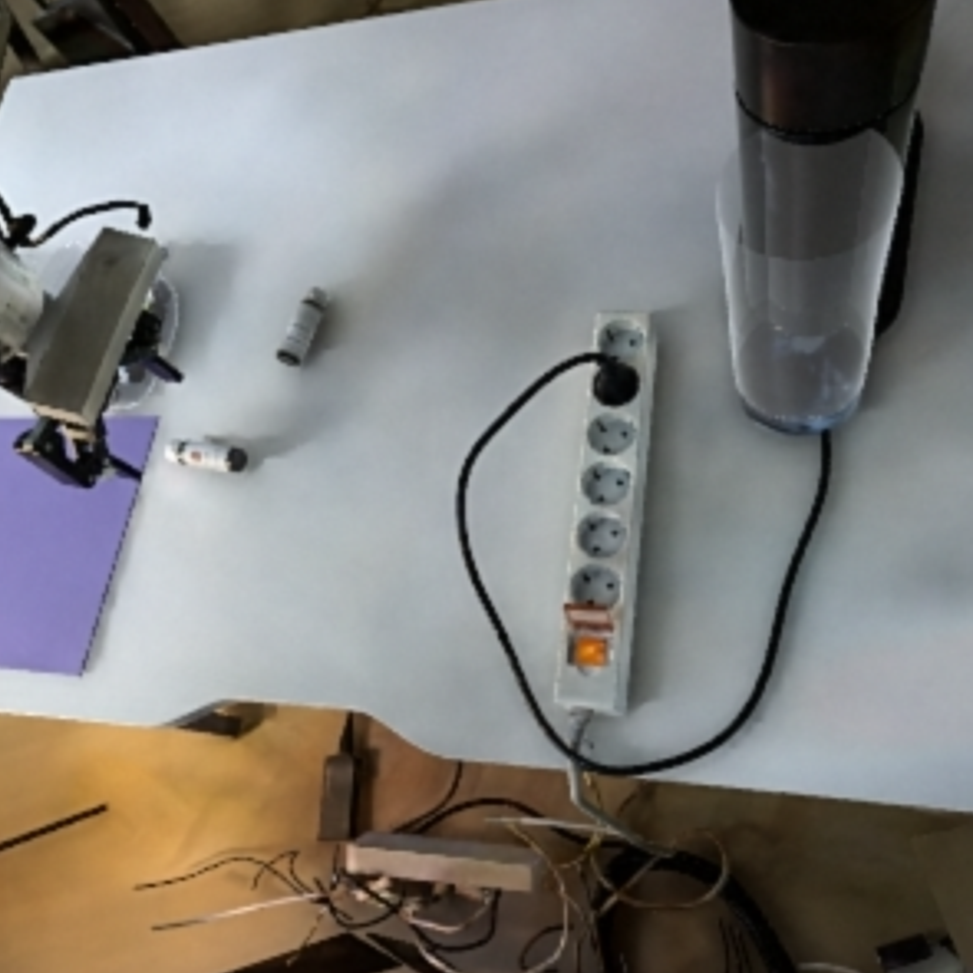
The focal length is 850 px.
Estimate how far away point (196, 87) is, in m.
1.019
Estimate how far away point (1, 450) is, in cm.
89.1
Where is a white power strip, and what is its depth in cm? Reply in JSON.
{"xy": [588, 568], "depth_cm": 64.2}
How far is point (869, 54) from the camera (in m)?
0.431
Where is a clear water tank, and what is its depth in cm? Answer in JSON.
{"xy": [780, 341], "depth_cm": 54.3}
